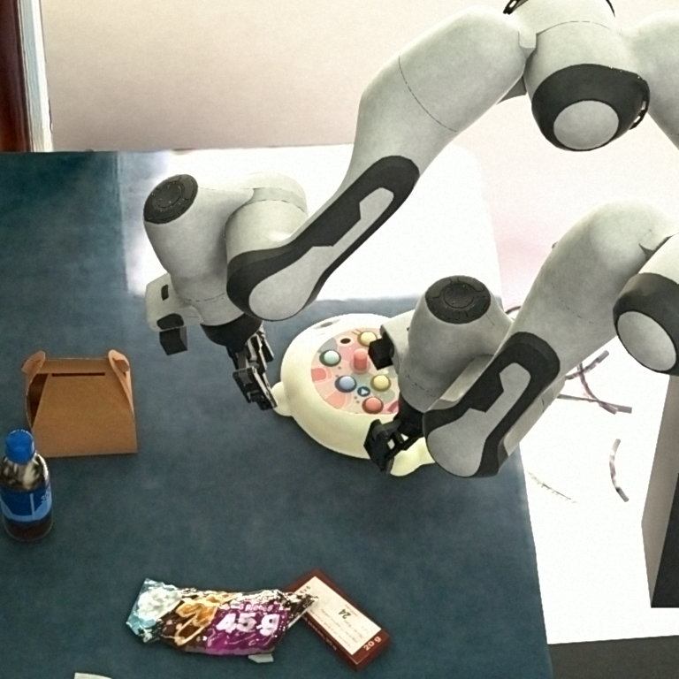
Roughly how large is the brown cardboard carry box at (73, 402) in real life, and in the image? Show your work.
Actual span ≈ 12.9 cm
Endpoints: (25, 407), (132, 398)
Span in the image = sqrt((132 - 25)^2 + (407 - 398)^2) = 107 px
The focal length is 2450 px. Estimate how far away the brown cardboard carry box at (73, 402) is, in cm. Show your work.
Depth = focal length * actual span / span in the image = 2450 * 12.9 / 107 = 295.4 cm
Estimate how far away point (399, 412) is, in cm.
279.9
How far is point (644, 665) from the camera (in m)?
3.414
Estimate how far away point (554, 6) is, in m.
2.579
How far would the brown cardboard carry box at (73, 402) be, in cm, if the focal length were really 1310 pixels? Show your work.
Depth = focal length * actual span / span in the image = 1310 * 12.9 / 107 = 157.9 cm
